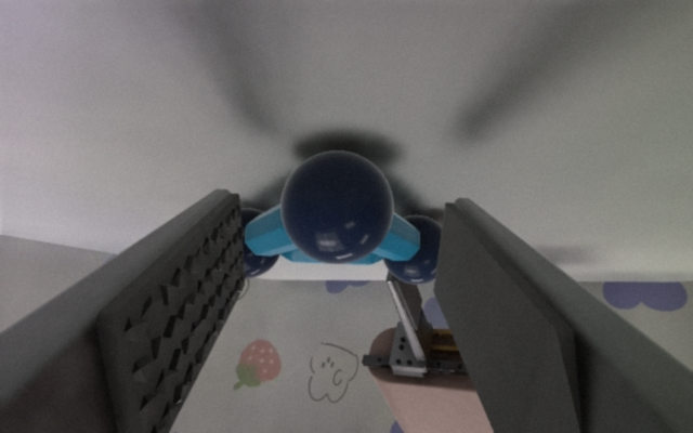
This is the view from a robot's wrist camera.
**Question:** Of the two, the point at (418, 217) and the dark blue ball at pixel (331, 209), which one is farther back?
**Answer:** I'd go with the point at (418, 217).

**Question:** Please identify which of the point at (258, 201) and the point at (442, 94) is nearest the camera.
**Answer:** It's the point at (442, 94).

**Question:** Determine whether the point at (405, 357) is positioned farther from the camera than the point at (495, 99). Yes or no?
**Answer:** Yes.

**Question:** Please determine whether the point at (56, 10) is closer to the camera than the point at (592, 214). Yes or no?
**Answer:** Yes.

